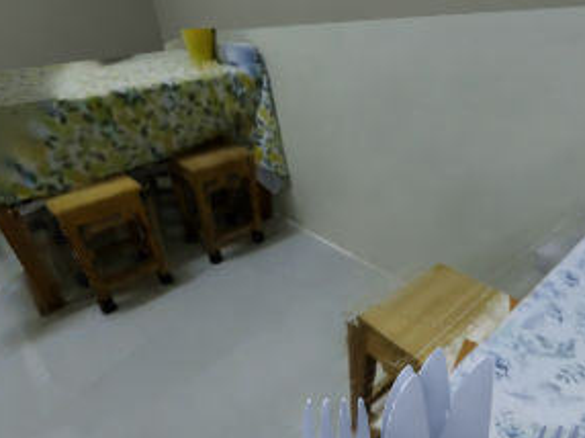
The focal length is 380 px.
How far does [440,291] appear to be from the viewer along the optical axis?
81.1cm

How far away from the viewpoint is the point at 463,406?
0.110 m

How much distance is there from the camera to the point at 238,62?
68.96 inches

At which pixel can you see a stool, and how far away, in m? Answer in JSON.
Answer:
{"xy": [60, 203], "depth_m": 1.352}

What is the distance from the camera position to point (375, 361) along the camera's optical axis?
0.791 metres

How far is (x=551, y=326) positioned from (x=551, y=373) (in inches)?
2.39

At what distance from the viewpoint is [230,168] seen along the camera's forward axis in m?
1.722

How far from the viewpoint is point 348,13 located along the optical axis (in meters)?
1.352

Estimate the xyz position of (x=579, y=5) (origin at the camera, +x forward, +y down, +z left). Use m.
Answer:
(0.843, -0.436, -0.615)

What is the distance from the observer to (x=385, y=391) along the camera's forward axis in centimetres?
94.3

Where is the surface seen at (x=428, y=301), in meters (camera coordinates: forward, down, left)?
(0.785, 0.190, -0.303)

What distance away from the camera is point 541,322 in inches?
13.19
